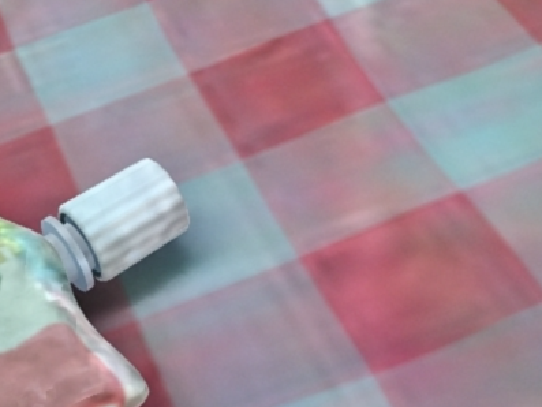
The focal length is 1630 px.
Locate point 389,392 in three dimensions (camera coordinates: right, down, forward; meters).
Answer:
(0.019, 0.030, 0.257)

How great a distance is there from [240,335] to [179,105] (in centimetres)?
6.5

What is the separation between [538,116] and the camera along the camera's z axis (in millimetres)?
300

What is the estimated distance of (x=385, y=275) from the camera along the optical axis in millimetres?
277

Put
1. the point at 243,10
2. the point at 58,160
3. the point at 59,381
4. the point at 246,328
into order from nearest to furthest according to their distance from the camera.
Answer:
the point at 59,381 < the point at 246,328 < the point at 58,160 < the point at 243,10

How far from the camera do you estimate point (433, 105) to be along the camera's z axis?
307 mm

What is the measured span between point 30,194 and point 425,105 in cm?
7.6

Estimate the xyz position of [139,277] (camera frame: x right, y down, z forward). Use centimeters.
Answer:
(-2.3, 1.3, 28.7)

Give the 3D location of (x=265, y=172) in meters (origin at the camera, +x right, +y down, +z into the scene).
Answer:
(-0.001, -0.006, 0.302)

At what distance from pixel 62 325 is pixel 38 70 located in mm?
98

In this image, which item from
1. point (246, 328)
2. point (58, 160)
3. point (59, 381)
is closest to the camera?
point (59, 381)

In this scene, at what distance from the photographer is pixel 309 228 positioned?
288mm

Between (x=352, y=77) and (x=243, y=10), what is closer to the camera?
(x=352, y=77)

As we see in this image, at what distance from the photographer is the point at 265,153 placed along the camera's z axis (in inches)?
12.04

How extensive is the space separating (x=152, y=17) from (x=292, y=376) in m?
0.11

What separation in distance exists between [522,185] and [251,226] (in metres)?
0.05

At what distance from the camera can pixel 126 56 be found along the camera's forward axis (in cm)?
33.7

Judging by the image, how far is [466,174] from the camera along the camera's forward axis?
29.2 centimetres

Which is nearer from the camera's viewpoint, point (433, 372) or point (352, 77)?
point (433, 372)

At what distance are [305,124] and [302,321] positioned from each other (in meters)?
0.05

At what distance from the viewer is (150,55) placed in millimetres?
335

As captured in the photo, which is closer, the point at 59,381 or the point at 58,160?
the point at 59,381

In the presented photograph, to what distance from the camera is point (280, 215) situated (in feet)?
0.96
